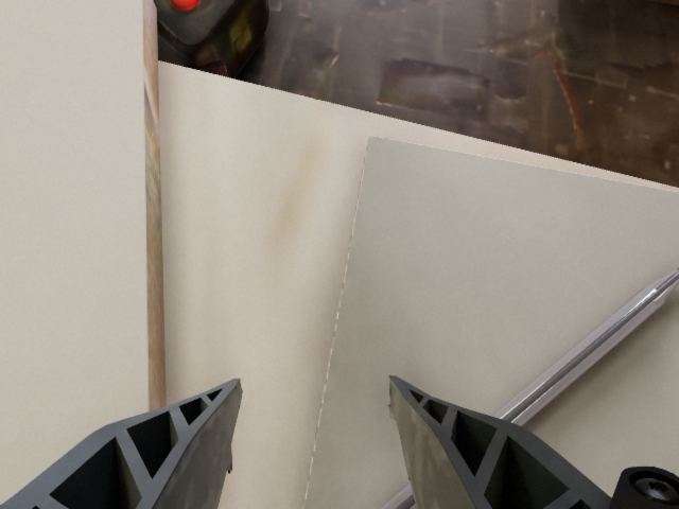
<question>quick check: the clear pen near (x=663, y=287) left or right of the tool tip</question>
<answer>Right.</answer>
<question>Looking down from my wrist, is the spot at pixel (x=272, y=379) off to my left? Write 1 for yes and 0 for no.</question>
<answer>1</answer>
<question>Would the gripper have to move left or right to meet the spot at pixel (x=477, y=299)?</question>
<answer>Right.</answer>
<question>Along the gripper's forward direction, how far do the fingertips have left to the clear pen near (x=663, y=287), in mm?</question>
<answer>Around 34 millimeters.</answer>
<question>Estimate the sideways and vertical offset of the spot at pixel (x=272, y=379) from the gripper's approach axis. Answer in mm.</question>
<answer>15 millimeters to the left, 13 millimeters down.</answer>
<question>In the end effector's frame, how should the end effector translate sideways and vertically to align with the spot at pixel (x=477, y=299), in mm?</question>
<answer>53 millimeters to the right, 16 millimeters up.</answer>
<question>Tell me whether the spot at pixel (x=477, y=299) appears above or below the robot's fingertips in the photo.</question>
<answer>Above.</answer>
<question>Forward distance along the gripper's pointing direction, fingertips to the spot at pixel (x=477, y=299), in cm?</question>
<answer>Around 3.9 centimeters.</answer>
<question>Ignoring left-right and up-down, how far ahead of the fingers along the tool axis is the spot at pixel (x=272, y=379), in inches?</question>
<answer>Around 1.8 inches.</answer>
